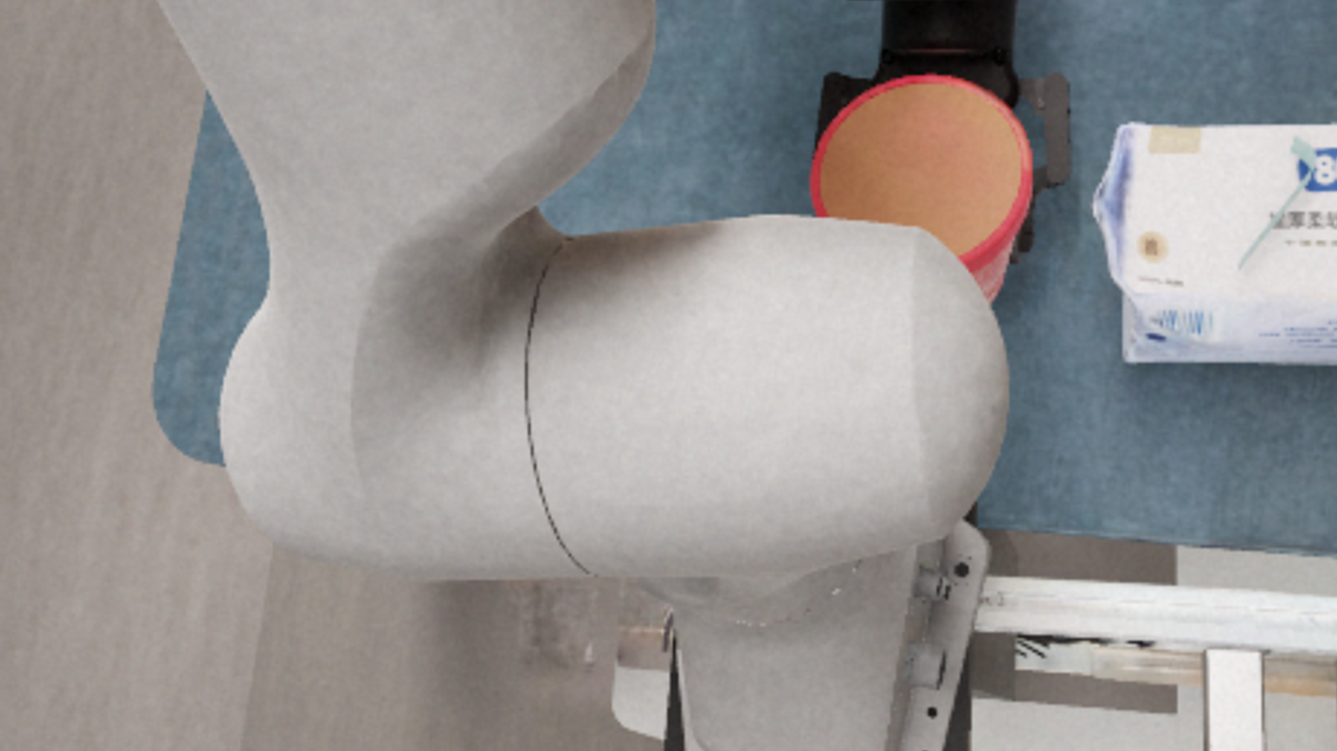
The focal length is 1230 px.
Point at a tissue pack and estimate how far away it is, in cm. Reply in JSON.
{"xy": [1332, 311], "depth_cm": 58.7}
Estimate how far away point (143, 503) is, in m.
1.778
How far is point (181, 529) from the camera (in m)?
1.748
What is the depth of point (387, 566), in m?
0.388
